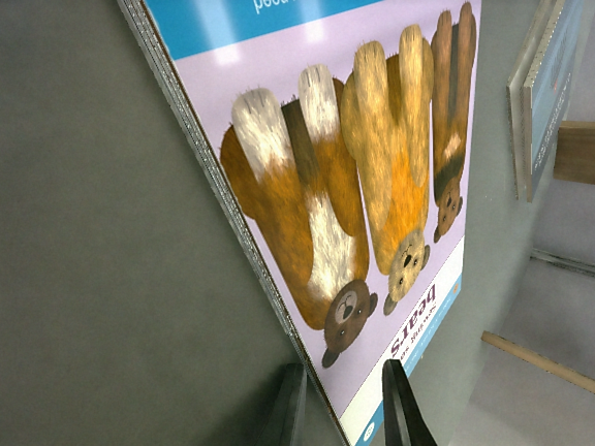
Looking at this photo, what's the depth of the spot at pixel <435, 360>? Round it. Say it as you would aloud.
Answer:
Twenty-seven centimetres.
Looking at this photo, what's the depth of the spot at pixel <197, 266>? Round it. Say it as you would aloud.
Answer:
Eight centimetres.
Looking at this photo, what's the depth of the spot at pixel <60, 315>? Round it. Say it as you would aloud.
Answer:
Six centimetres.
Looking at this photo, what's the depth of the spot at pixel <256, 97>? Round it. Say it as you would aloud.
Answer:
Seven centimetres.
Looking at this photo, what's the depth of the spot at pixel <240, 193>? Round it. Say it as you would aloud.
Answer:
Seven centimetres.
